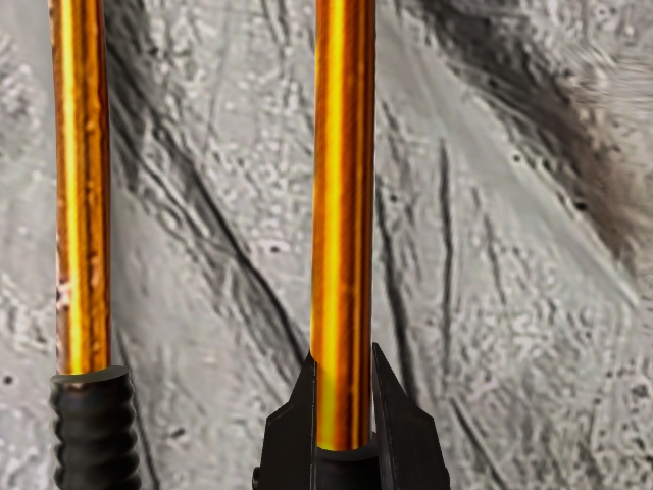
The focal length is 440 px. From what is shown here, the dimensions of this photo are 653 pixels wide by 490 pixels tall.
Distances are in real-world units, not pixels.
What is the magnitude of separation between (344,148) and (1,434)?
0.182m

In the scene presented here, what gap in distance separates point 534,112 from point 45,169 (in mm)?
203

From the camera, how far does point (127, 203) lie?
0.181 metres

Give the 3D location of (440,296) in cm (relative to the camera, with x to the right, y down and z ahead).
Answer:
(4.7, 2.1, 18.1)

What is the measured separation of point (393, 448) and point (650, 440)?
14.7cm

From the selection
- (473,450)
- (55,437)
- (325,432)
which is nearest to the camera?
(325,432)

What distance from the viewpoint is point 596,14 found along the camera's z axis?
0.596ft

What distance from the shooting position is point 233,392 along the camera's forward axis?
0.180 meters

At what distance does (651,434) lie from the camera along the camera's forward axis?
0.181 m

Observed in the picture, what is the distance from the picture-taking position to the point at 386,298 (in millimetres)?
181

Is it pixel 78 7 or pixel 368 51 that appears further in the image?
pixel 78 7

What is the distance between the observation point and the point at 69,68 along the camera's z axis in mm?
159

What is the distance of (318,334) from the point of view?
127mm

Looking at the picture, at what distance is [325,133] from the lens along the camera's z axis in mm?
127

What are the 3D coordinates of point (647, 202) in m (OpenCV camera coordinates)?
(0.132, -0.017, 0.181)

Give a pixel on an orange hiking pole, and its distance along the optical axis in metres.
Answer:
[77, 401], 0.152 metres

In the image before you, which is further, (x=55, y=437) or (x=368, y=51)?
(x=55, y=437)

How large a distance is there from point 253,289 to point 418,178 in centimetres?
8.2
